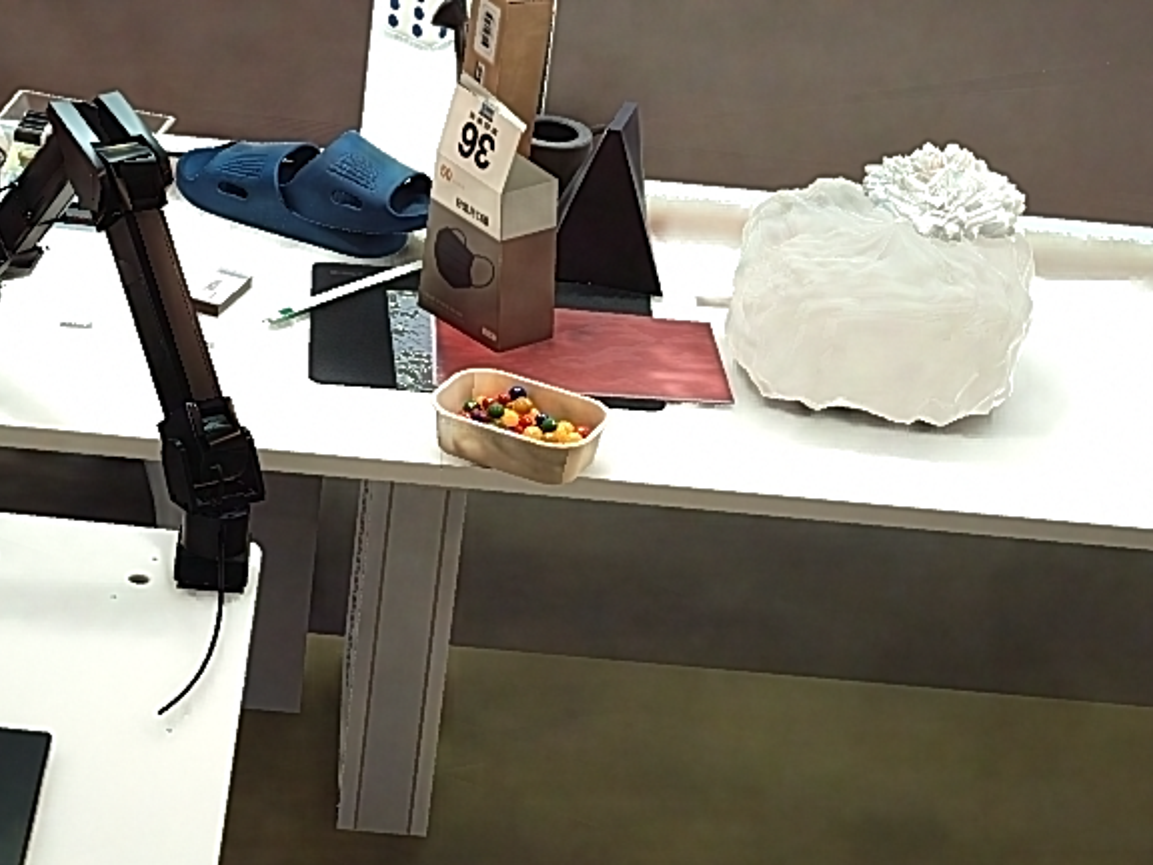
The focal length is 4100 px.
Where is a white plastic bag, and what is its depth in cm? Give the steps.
Position in the image: (833, 319)
Edge pixels: (730, 350), (1032, 255)
Span in pixels = √((1032 - 730)² + (350 - 255)²) = 317 px
True span ≈ 33.9 cm
Distance = focal length · true span / span in pixels = 4100 · 33.9 / 317 = 438.5 cm
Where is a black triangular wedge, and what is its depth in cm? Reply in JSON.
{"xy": [601, 229], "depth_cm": 438.5}
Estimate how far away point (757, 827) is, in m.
4.93
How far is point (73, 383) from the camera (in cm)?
408.8
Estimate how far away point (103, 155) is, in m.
3.74
